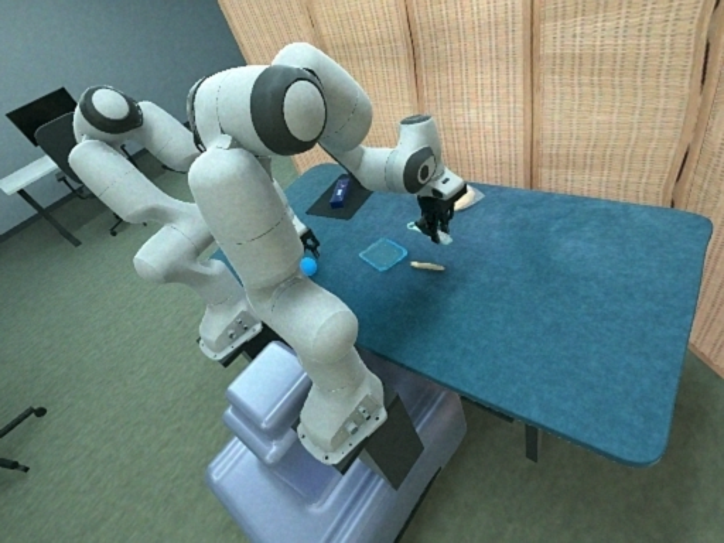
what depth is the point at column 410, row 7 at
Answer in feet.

4.0 ft

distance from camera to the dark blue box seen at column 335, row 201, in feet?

4.9 ft

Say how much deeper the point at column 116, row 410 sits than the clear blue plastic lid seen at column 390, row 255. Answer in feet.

2.9 ft

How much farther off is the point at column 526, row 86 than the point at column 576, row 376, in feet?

1.3 ft

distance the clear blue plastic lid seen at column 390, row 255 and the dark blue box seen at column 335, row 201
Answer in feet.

1.4 ft

